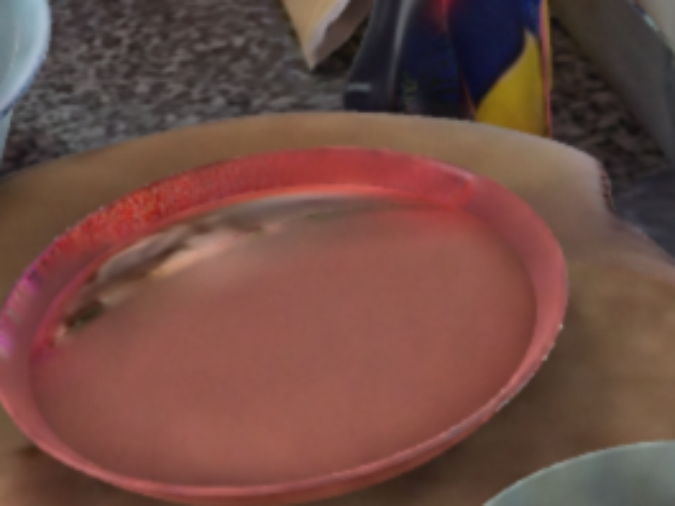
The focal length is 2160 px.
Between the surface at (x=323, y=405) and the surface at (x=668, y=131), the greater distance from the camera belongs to the surface at (x=668, y=131).
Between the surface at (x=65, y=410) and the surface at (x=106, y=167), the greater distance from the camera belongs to the surface at (x=106, y=167).
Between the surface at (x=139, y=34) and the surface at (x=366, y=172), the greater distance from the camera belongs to the surface at (x=139, y=34).
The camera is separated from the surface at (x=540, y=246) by 27.0 in.
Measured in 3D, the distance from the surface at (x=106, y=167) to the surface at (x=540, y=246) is 7.8 in.
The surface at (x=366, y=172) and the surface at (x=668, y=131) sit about 7.9 in from each other.
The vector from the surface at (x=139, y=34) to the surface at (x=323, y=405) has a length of 18.1 in.
